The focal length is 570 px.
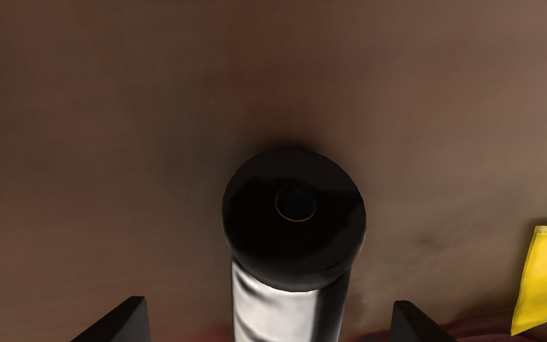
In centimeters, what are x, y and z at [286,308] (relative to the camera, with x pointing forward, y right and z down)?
(10.2, 0.2, 2.5)

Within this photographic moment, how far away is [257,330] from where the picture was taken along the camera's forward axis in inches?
4.39

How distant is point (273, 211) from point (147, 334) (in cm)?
3.7

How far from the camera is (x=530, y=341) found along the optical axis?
0.541 ft

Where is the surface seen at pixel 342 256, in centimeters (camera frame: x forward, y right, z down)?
(9.4, 1.1, 1.4)

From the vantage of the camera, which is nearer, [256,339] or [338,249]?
[338,249]

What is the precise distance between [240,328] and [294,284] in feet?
0.10

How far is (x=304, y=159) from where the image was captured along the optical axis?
4.24 inches

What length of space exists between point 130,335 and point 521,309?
0.10 m

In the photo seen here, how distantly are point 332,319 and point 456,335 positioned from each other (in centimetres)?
7.0

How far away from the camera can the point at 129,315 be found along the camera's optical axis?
9.8 centimetres

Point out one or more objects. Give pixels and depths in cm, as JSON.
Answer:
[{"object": "black white cylinder", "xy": [311, 204], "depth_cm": 10.4}]

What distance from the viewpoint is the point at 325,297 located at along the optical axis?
0.335 feet

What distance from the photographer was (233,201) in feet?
0.33

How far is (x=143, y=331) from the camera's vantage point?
10.8 centimetres

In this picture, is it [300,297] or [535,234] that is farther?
[535,234]

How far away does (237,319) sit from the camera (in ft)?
0.39
